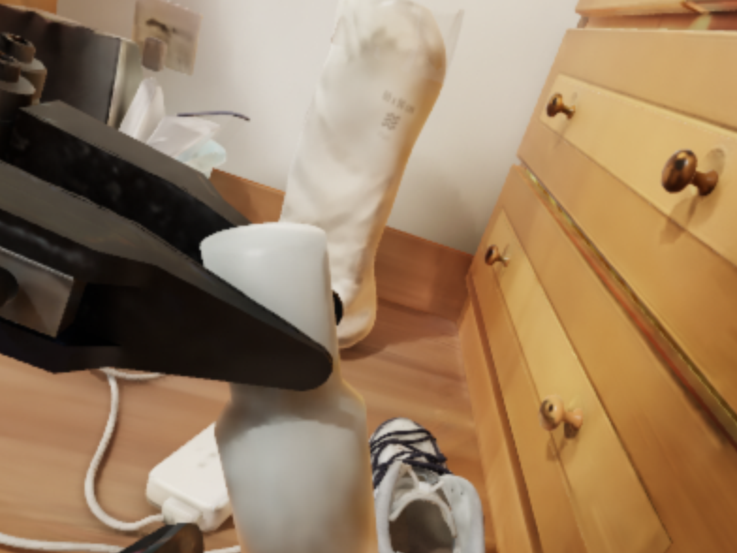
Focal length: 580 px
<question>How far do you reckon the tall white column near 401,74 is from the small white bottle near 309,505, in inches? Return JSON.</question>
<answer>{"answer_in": 24.9}</answer>
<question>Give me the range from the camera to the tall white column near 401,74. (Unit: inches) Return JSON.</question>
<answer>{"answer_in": 26.6}</answer>
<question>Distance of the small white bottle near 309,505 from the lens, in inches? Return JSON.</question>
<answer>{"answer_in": 4.1}</answer>
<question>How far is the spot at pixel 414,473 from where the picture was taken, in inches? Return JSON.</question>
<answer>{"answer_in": 20.0}</answer>
